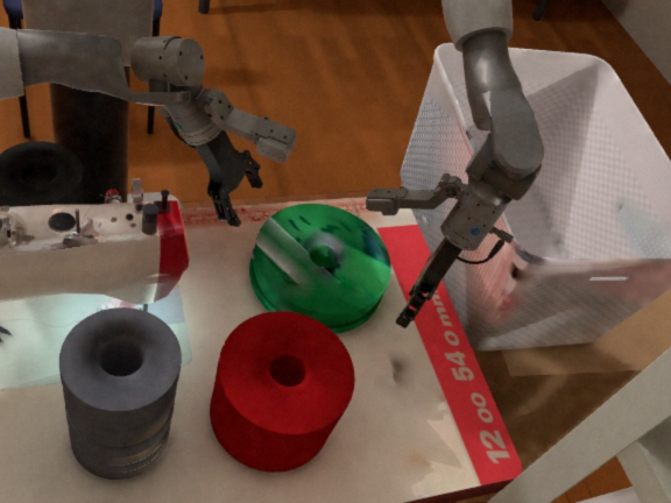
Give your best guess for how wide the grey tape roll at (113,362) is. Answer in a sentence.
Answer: I'd put it at 118 millimeters.
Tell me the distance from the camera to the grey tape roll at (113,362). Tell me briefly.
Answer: About 825 millimeters from the camera.
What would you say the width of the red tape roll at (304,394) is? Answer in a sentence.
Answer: My estimate is 164 millimeters.
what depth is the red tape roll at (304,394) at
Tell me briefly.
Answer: Depth: 874 millimeters.
